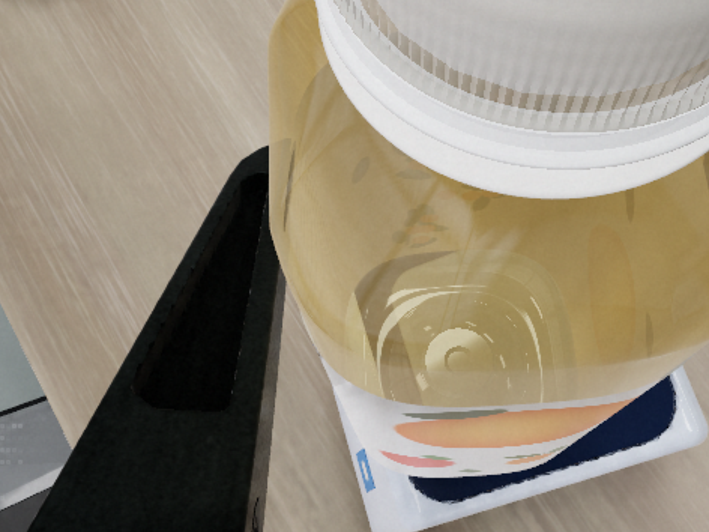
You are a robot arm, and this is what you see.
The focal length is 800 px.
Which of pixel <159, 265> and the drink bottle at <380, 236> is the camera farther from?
Pixel <159, 265>

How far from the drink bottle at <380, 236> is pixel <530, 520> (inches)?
Approximately 9.5 in

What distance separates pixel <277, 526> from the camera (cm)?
Approximately 30.0 cm

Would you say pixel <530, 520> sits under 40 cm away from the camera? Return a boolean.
True

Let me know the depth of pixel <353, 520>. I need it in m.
Approximately 0.297 m

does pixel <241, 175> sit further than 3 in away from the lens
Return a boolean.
True

